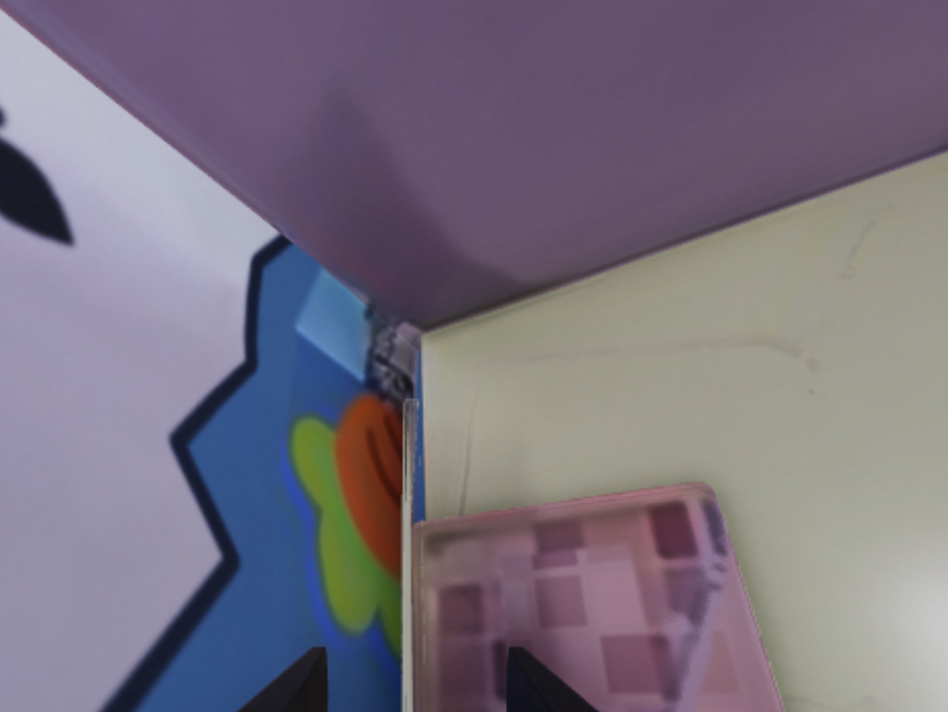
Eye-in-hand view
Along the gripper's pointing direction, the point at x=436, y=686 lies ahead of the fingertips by 7 centimeters.
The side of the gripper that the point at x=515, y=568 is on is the right.
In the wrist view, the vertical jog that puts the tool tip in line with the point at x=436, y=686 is 6 centimeters down.
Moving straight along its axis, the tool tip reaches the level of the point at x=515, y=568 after 8 centimeters.
